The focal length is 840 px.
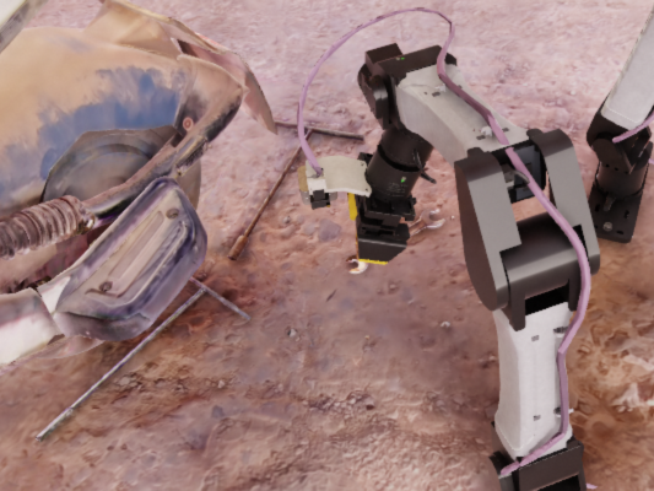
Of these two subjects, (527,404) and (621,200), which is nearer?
(527,404)

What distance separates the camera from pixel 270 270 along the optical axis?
1197 mm

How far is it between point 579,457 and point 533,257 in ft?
0.886

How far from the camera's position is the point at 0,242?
0.817 metres

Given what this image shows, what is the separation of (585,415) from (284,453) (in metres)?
0.367

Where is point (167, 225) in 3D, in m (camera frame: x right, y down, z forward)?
(-0.172, -0.022, 0.918)

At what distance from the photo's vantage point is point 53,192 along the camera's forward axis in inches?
36.97

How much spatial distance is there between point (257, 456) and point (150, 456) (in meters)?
0.130

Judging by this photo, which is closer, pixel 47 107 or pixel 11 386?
pixel 47 107

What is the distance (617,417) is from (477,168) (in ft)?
1.676

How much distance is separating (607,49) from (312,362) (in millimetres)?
766

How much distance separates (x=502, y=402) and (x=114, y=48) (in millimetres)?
553

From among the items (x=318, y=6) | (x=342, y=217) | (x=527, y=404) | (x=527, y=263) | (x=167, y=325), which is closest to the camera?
(x=527, y=263)

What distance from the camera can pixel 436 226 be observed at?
1206 millimetres

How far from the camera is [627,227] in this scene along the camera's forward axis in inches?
45.53

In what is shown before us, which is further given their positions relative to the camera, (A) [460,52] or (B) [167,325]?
(A) [460,52]

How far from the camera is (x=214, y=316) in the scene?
3.793 ft

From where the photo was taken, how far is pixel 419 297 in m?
1.139

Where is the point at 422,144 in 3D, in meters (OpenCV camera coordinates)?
(0.101, -0.106, 0.885)

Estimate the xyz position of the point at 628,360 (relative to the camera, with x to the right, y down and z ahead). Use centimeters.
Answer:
(38.1, 14.5, 105.7)

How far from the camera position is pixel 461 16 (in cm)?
152.0

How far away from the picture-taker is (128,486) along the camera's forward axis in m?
1.006

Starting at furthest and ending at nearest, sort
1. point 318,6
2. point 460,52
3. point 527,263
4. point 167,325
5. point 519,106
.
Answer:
point 318,6
point 460,52
point 519,106
point 167,325
point 527,263
